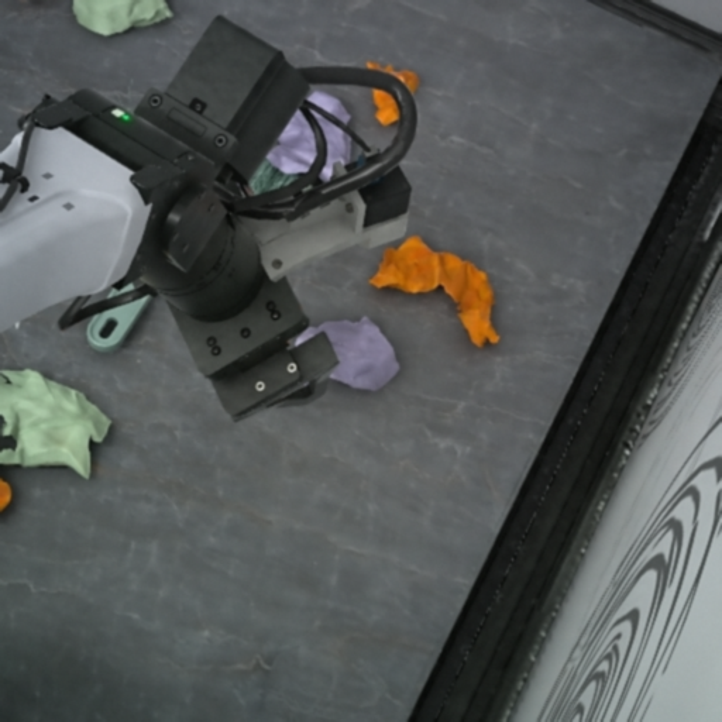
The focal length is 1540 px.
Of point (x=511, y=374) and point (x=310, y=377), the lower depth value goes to point (x=310, y=377).
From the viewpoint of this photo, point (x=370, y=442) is 99.6 cm away.
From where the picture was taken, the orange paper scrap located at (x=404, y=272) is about 104.7 cm away.
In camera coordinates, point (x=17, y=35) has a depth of 111.3 cm.
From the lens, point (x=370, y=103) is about 112.6 cm away.
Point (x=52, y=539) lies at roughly 93.7 cm from the camera.
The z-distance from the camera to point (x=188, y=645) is 91.7 cm.
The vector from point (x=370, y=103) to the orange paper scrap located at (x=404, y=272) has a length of 15.2 cm.
